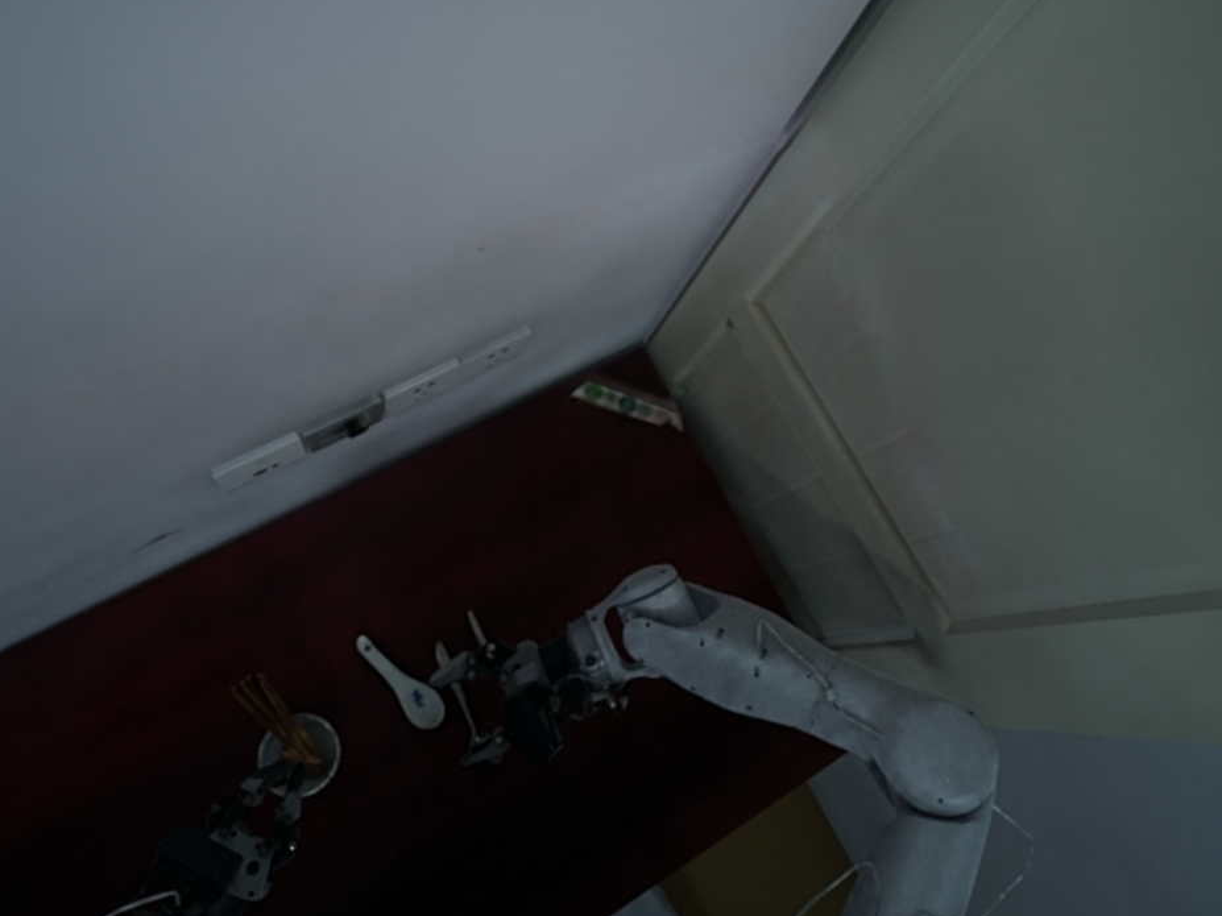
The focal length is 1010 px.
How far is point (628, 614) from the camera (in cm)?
105.0
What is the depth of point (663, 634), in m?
1.03
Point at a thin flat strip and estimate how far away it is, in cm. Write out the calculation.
Location: (618, 405)
Edge pixels: (577, 390), (681, 420)
Size in pixels = sqrt((681 - 577)**2 + (420 - 390)**2) = 108 px
Physical size ~ 15.6 cm
Depth = focal length * physical size / size in pixels = 1010 * 15.6 / 108 = 145.9 cm
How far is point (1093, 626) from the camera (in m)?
0.86
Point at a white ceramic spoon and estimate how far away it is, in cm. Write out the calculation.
Location: (423, 699)
Edge pixels: (357, 640), (440, 723)
Size in pixels = sqrt((440 - 357)**2 + (723 - 640)**2) = 117 px
Physical size ~ 14.5 cm
Depth = focal length * physical size / size in pixels = 1010 * 14.5 / 117 = 125.2 cm
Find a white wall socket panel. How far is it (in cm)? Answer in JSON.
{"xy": [450, 371], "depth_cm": 105.1}
